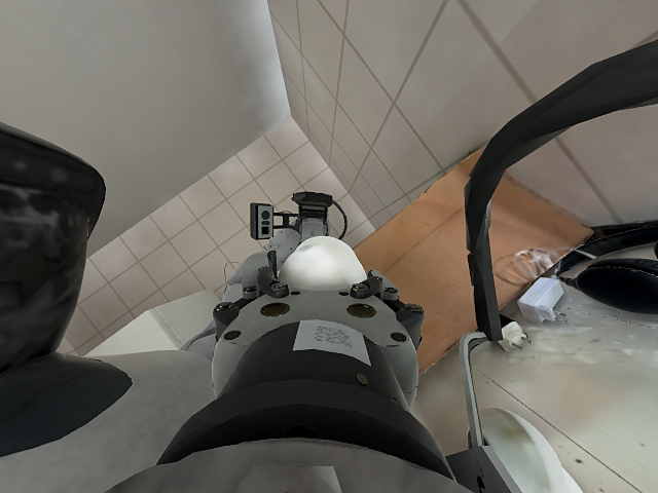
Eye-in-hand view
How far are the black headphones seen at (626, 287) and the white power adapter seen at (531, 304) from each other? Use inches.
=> It's about 4.5 in.
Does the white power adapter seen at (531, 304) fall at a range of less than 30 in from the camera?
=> yes
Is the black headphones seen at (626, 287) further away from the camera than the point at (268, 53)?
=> no
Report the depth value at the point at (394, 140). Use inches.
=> 35.1 in.
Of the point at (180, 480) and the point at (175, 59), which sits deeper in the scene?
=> I think the point at (175, 59).
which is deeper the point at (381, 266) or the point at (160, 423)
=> Looks like the point at (381, 266).
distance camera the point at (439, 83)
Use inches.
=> That's 22.5 in.
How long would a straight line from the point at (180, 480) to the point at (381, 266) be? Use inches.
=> My estimate is 21.4 in.
